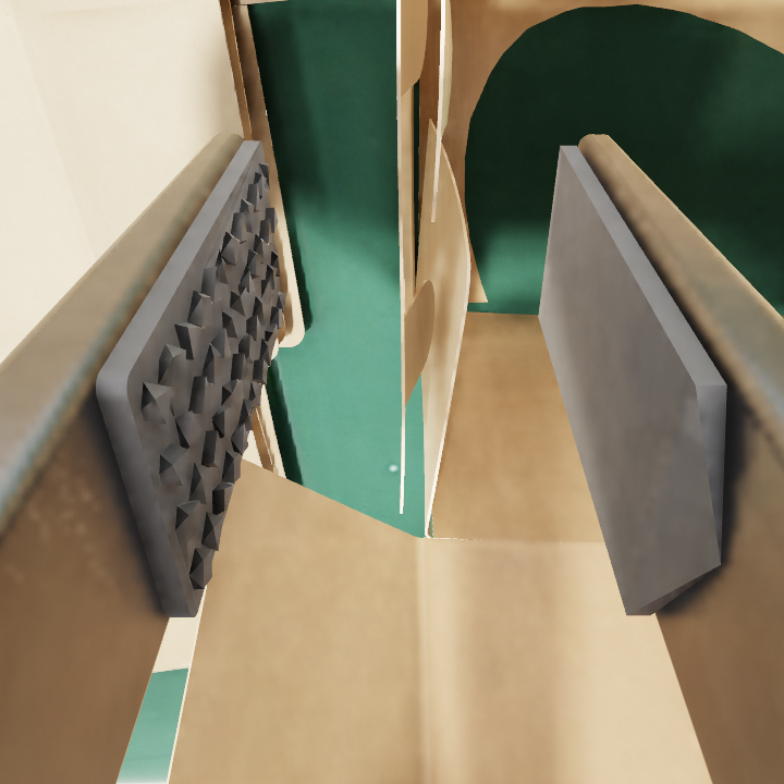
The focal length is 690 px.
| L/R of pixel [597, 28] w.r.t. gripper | right |
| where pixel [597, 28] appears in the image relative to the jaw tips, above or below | above |
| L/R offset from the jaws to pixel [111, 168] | 8 cm left |
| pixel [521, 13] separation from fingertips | 11 cm |
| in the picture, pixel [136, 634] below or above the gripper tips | below |
